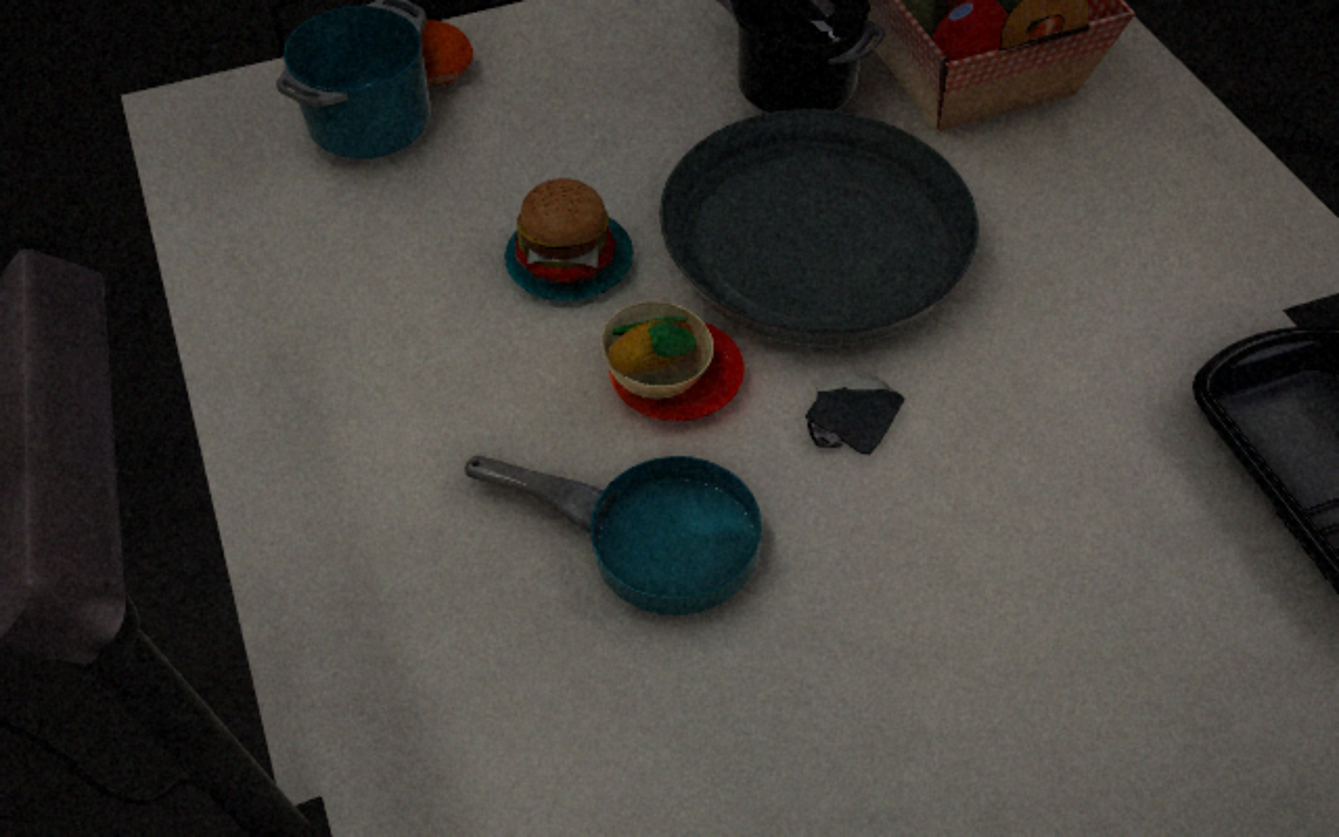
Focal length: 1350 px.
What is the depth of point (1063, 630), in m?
0.87
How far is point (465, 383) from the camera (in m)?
1.00
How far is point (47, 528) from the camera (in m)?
0.43
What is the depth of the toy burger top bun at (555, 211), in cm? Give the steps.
Real size ≈ 6.3 cm
Edge pixels: (521, 211), (604, 211)
Apparent size = 604 − 521 = 83 px
Depth = focal length × real size ÷ apparent size = 1350 × 6.3 ÷ 83 = 102.5 cm
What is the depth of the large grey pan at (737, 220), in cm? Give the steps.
Real size ≈ 24.9 cm
Edge pixels: (661, 227), (978, 227)
Apparent size = 978 − 661 = 317 px
Depth = focal length × real size ÷ apparent size = 1350 × 24.9 ÷ 317 = 106.0 cm
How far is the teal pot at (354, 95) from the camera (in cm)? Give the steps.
Real size ≈ 13.4 cm
Edge pixels: (349, 6), (356, 158)
Apparent size = √((356 − 349)² + (158 − 6)²) = 152 px
Depth = focal length × real size ÷ apparent size = 1350 × 13.4 ÷ 152 = 119.0 cm
